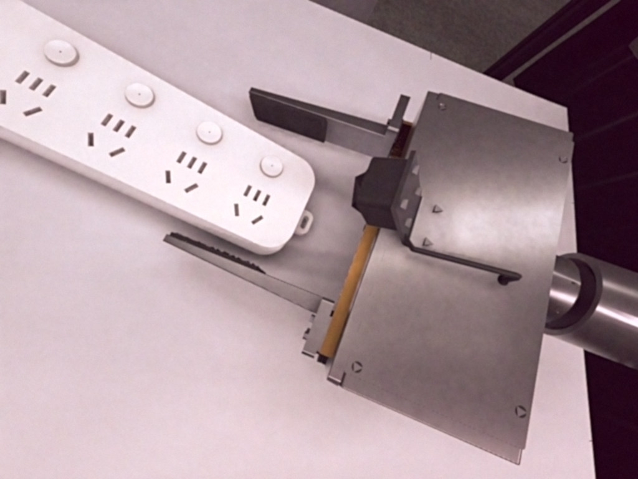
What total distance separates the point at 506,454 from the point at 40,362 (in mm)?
234

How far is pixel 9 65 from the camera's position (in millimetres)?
138

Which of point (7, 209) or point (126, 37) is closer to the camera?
point (7, 209)

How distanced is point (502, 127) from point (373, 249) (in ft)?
0.33

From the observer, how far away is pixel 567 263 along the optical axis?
0.437 ft

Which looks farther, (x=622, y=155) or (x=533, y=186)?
(x=622, y=155)

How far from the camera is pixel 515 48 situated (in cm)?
107.1

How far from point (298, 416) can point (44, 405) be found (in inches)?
5.71

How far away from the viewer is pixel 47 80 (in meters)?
0.14

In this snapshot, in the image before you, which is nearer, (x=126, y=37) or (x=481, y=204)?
(x=481, y=204)

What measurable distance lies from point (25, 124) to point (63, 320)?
0.11m

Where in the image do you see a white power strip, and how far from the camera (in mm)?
[73,78], 147 mm

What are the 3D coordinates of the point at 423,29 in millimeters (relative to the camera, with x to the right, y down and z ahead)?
(470, -942, 1198)

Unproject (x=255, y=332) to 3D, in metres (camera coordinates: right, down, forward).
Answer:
(-0.044, 0.064, 0.186)

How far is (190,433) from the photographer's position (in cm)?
16.5

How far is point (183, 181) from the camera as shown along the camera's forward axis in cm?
15.6

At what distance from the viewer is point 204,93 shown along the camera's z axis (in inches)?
7.85

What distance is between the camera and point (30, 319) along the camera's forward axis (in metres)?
0.15
